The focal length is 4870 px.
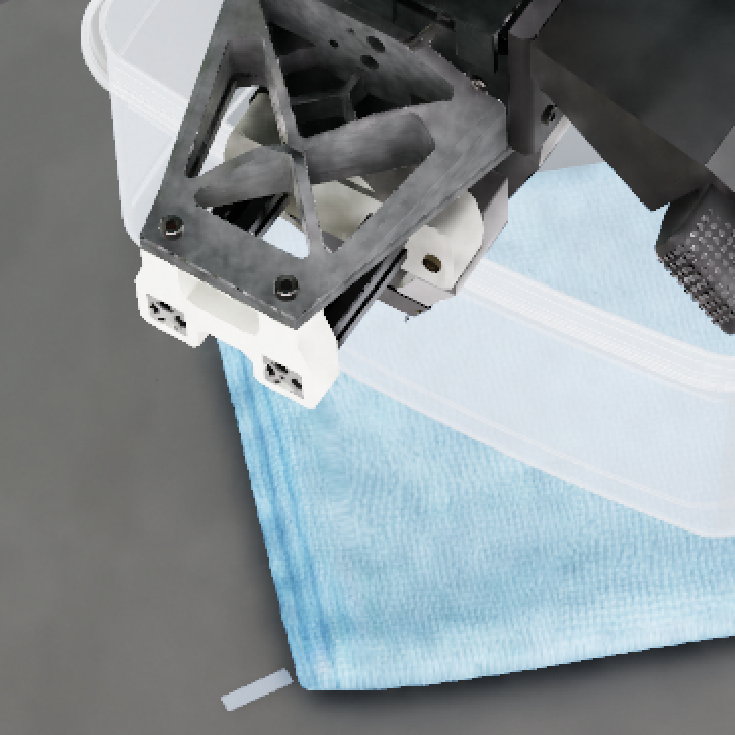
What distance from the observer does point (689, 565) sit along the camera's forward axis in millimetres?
1257

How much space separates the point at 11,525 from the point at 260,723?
8.8 centimetres

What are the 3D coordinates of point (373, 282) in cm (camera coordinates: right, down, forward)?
(0.1, -1.8, 105.4)

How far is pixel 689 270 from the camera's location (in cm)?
97.7

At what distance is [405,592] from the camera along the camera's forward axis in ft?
4.106

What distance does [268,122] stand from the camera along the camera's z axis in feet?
3.502

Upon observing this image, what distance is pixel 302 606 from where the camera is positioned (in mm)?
1253

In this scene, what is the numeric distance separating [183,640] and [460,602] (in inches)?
2.83

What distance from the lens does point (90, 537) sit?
1269 mm

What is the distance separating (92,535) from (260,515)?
4.4 centimetres

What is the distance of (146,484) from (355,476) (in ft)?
0.181

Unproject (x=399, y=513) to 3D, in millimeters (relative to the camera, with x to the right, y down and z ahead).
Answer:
(8, 38, 1264)

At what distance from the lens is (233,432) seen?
4.226ft

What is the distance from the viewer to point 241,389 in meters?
1.291

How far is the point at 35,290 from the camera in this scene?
4.309 ft

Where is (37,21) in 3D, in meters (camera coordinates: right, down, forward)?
(-0.092, -0.097, 1.366)

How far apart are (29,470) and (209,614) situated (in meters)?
0.065
